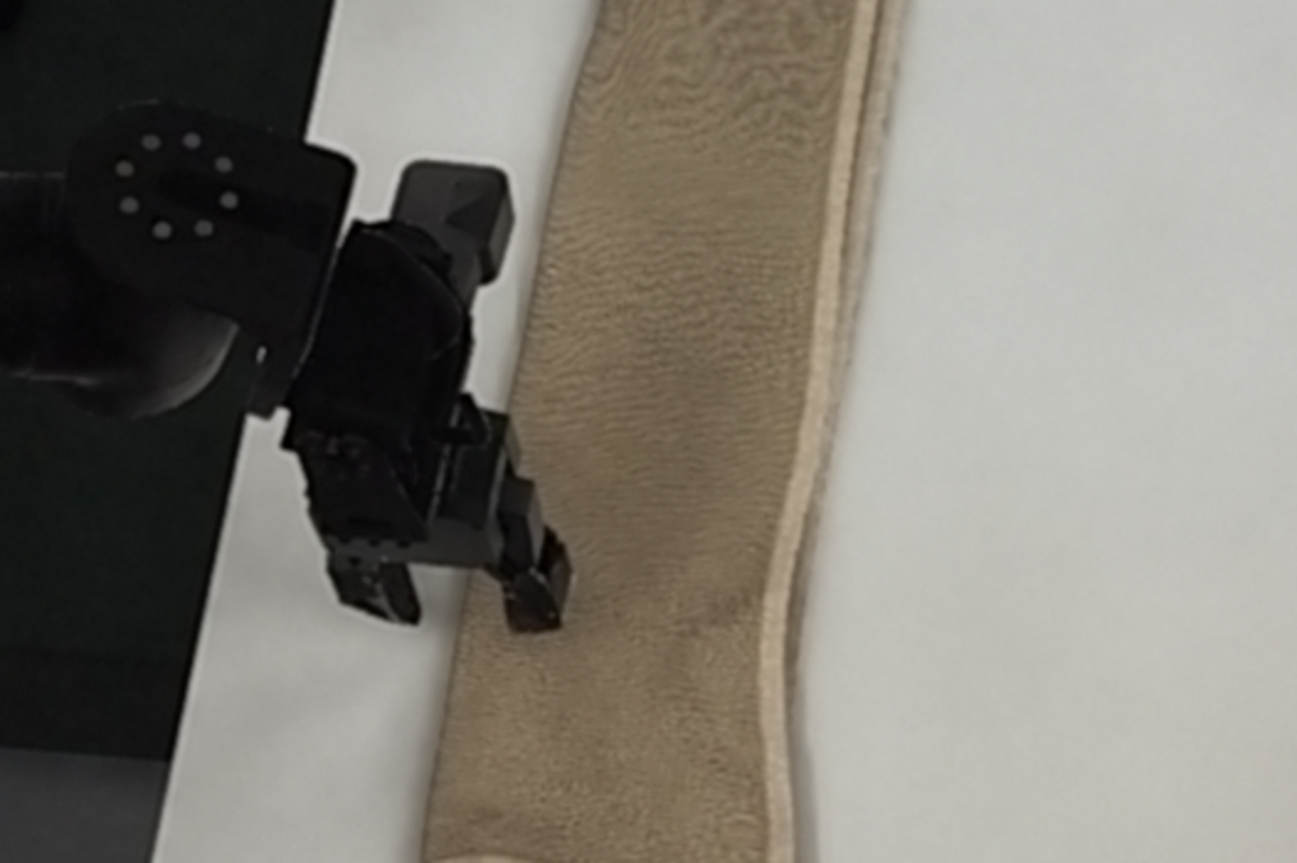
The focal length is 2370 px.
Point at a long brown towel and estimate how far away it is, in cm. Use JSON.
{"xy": [541, 785], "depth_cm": 110.2}
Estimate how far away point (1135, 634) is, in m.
1.181
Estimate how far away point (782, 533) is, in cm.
118.3
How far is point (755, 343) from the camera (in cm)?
124.5
